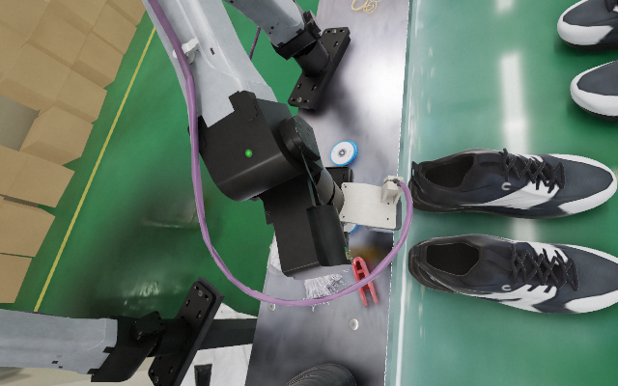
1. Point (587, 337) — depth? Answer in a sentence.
It's 314mm away.
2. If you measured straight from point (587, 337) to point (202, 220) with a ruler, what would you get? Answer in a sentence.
That's roughly 427mm.
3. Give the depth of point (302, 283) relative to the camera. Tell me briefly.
Approximately 486mm.
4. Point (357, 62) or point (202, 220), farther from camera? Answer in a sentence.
I'd go with point (357, 62).
